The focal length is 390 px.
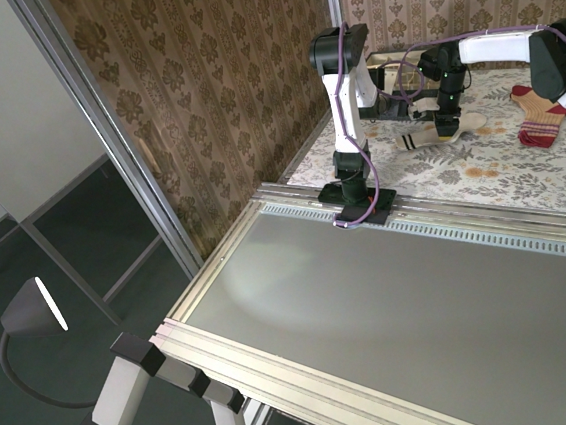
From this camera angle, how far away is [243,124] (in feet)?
3.620

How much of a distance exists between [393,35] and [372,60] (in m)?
0.118

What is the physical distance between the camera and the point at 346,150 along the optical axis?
93.2cm

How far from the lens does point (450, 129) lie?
3.432 feet

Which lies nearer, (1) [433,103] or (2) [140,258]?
(1) [433,103]

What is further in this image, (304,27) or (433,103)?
(304,27)

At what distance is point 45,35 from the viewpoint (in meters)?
0.616

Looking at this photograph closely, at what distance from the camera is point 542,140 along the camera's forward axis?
1016 mm

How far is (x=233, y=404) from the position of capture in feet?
1.860

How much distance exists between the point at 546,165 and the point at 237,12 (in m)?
0.873

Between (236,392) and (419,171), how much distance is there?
2.502ft

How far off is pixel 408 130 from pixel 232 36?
60.0cm

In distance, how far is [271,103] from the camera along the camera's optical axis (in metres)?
1.216

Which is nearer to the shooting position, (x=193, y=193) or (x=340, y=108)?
(x=340, y=108)

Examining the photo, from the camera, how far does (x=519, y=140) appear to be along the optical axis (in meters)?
1.030

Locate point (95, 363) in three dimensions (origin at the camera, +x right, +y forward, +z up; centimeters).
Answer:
(-88.8, 186.0, -71.0)

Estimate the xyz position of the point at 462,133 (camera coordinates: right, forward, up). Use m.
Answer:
(0.527, 1.146, 0.233)
